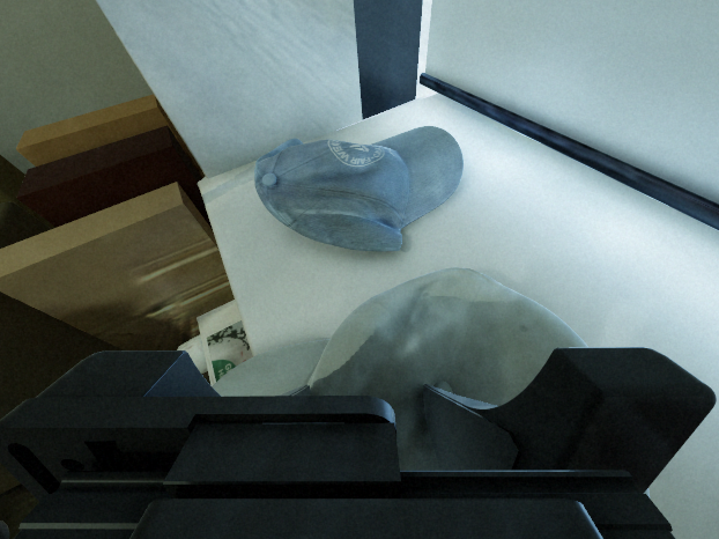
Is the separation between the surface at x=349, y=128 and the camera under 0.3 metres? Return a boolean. false
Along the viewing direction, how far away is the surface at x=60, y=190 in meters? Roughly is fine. 0.60 metres
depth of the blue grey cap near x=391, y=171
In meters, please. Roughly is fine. 0.29 metres
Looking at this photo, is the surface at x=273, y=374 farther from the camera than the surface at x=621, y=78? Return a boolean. false
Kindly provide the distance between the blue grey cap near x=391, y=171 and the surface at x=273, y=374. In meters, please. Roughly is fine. 0.23 metres
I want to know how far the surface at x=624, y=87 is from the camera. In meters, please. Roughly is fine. 0.24 metres
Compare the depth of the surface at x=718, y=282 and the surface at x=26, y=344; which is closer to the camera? the surface at x=718, y=282
